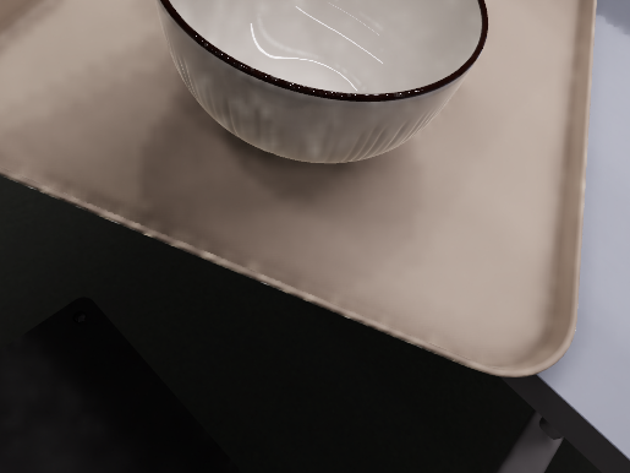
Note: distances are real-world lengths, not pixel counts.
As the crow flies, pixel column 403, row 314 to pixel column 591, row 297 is 8.7 centimetres.
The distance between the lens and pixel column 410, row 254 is 19.1 centimetres.
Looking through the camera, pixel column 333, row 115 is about 14.3 centimetres away.
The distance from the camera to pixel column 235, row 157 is 20.1 centimetres.
